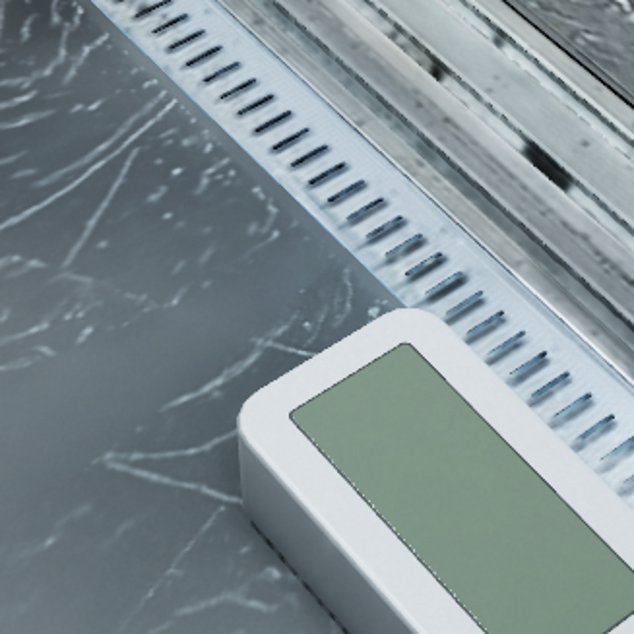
Looking at this photo, what's the depth of the point at (30, 59)? Roughly is fine.
Answer: The depth is 27 in.
Determine whether the point at (592, 507) or the point at (561, 12) is closer to the camera.
Answer: The nearer one is the point at (592, 507).
Is the point at (101, 101) or is the point at (501, 596) the farther one from the camera?
Answer: The point at (101, 101) lies farther out.
Looking at this photo, what's the depth of the point at (187, 278)? Roughly is fine.
Answer: Roughly 24 in.
